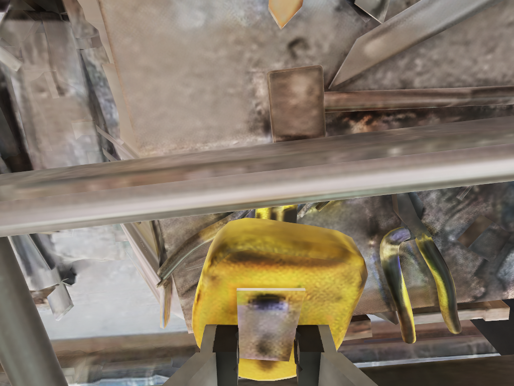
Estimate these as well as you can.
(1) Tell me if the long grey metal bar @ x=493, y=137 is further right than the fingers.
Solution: yes
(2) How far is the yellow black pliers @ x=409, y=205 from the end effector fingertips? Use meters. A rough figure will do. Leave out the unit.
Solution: 0.20
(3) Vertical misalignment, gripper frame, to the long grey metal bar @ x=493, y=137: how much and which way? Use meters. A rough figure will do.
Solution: up 0.07
